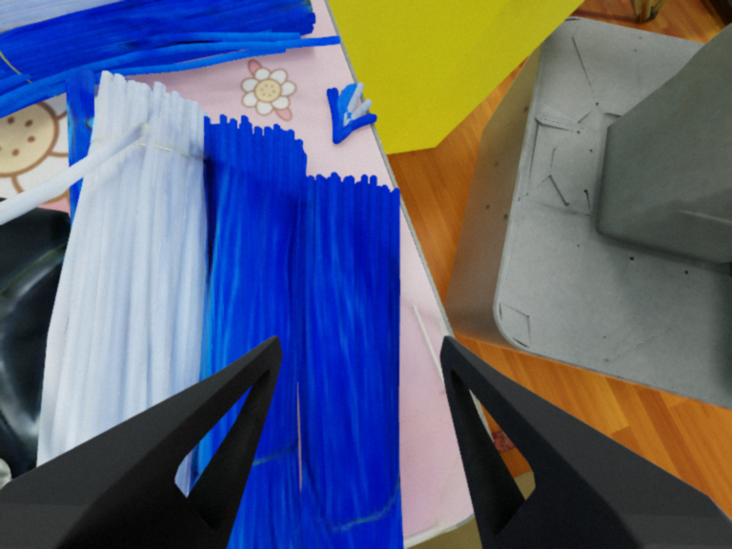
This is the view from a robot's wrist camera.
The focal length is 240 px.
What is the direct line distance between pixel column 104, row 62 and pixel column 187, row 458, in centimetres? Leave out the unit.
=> 31.6
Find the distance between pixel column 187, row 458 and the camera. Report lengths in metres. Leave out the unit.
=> 0.129
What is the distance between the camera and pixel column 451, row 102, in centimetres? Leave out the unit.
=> 38.9
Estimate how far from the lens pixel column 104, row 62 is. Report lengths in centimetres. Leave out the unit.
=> 20.2
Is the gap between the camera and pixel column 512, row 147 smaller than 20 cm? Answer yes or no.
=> no
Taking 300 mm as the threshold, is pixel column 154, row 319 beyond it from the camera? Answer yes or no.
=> no
